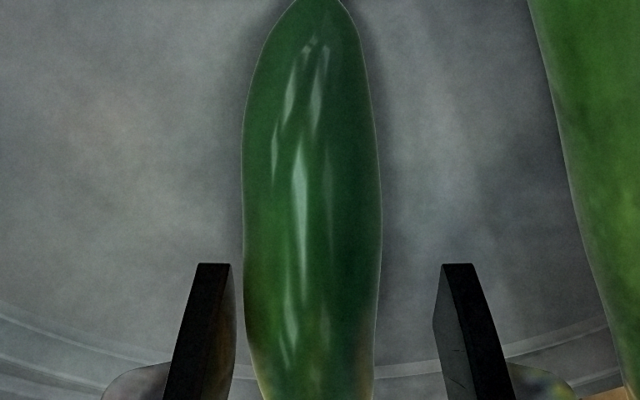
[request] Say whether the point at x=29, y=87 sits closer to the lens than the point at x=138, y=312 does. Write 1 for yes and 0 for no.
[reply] 1
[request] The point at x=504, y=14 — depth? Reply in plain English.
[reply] It's 0.103 meters away.
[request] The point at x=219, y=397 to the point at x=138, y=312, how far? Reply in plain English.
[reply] My estimate is 0.056 meters.
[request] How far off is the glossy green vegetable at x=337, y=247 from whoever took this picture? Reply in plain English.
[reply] Its depth is about 0.105 meters.
